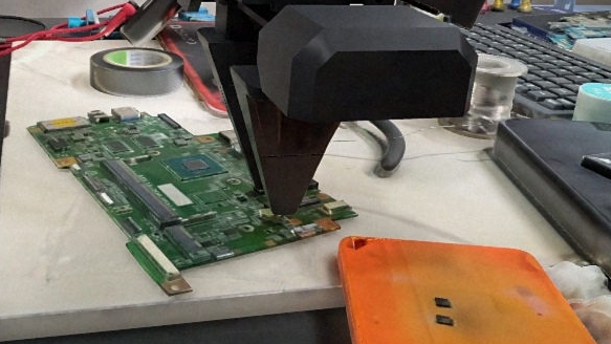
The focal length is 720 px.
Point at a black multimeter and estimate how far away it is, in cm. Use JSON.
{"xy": [145, 17], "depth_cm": 60.5}
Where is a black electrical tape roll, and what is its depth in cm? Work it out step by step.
Location: (131, 74)
Edge pixels: (89, 72), (184, 72)
Span in the image = 184 - 89 = 95 px
Actual span: about 6.8 cm
Depth = focal length * actual span / span in the image = 720 * 6.8 / 95 = 51.5 cm
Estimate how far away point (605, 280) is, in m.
0.290
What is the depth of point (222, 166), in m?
0.386
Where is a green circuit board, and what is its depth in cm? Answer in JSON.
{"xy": [197, 196], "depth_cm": 34.8}
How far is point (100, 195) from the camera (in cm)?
34.3
